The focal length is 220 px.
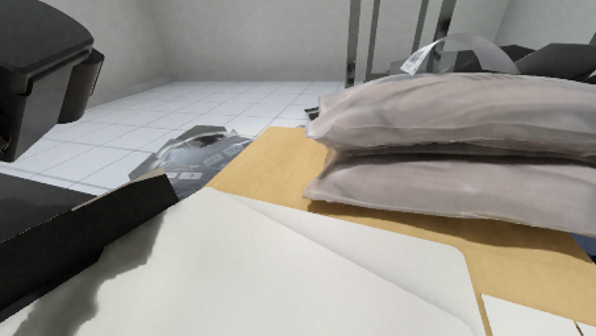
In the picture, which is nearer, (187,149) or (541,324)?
(541,324)

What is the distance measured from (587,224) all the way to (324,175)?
26.1cm

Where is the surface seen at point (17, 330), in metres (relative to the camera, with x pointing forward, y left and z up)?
(0.195, 0.265, -0.153)

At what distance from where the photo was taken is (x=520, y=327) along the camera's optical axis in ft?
0.62

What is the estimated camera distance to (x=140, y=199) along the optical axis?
0.29m

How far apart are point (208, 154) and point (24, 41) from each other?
0.80m

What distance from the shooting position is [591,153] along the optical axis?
10.53 inches

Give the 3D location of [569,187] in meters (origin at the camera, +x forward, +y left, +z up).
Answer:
(0.232, -0.270, -0.020)

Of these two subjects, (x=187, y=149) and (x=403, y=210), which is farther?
(x=187, y=149)

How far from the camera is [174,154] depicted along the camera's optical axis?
0.99 metres

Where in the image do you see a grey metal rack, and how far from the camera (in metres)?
(350, 61), 0.886 metres

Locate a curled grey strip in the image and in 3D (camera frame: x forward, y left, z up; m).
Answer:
[491, 58], at (0.306, -0.256, 0.145)

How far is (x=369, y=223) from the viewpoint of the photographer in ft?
0.96

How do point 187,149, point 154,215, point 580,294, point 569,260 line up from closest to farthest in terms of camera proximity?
point 580,294 → point 569,260 → point 154,215 → point 187,149

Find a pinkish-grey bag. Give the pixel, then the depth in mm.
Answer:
(391,181), 282 mm

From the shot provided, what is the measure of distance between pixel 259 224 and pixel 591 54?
2.273ft

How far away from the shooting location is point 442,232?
276 mm

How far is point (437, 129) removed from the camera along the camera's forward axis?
0.842 feet

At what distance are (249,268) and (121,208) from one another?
191 millimetres

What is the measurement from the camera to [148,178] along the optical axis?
29.3 centimetres
